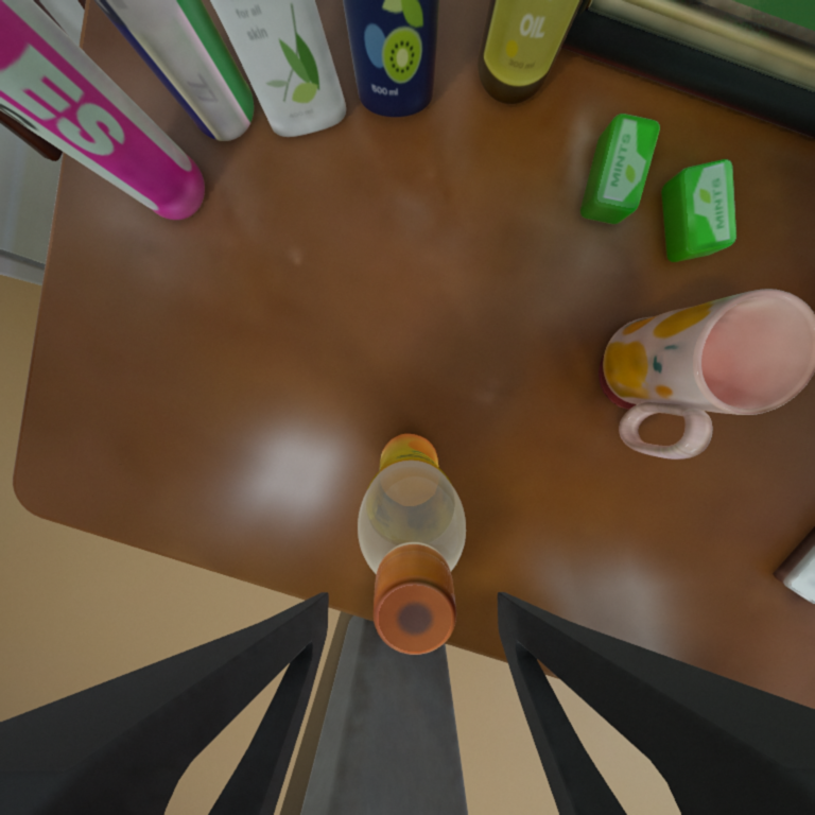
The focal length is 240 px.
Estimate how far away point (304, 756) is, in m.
0.35
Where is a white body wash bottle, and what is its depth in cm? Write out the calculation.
Position in the image: (284, 53)
Endpoints: (247, 74), (325, 37)
Span in the image = √((325 − 247)² + (74 − 37)²) = 86 px
True span ≈ 7.2 cm
Depth = focal length × true span / span in the image = 240 × 7.2 / 86 = 20.1 cm
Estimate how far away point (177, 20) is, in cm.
18.0
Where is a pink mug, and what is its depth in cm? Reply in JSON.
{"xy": [751, 333], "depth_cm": 21.4}
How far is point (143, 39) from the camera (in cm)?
18.2
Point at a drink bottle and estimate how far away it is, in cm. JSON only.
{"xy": [387, 517], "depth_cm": 12.1}
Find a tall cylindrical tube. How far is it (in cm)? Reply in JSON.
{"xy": [46, 101], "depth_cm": 16.0}
